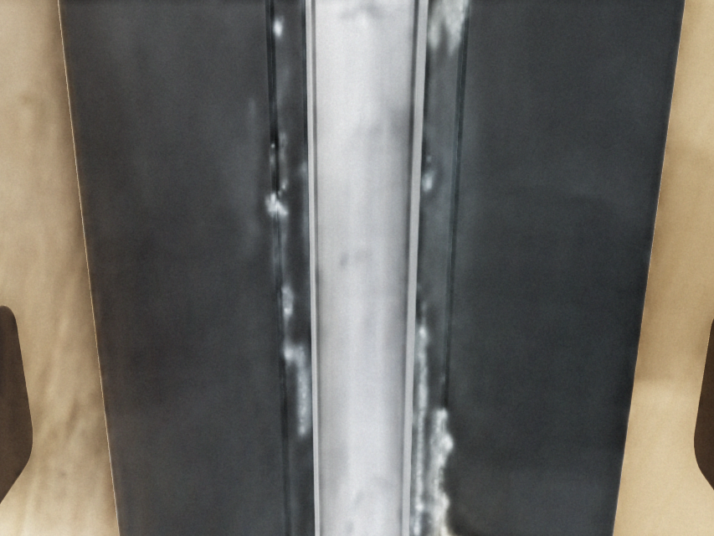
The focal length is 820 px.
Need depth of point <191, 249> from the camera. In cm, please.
9.9 centimeters, roughly.

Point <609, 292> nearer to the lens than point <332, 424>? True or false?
True.

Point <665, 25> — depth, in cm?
Estimated at 8.9 centimeters.

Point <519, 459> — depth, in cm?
Approximately 10.8 centimeters.

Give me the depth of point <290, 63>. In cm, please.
It's roughly 9.1 centimeters from the lens.

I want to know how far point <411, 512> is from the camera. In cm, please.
The camera is 11.1 centimeters from point <411, 512>.

